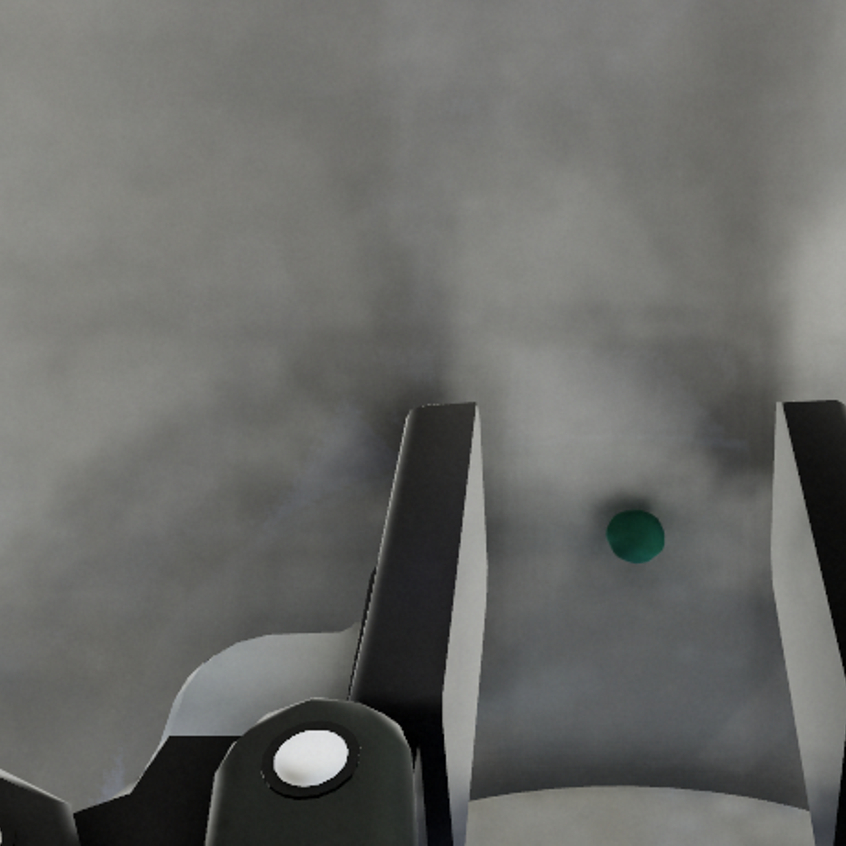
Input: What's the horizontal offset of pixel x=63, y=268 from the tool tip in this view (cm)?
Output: 5.3 cm left
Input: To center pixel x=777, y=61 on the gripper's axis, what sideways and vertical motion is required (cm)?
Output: 1.2 cm right and 3.9 cm up
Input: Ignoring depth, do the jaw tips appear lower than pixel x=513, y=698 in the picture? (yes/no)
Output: no
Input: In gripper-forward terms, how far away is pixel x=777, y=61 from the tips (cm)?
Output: around 0.8 cm
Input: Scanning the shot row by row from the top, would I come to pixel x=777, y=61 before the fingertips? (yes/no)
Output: yes
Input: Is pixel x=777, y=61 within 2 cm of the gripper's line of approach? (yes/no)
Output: no
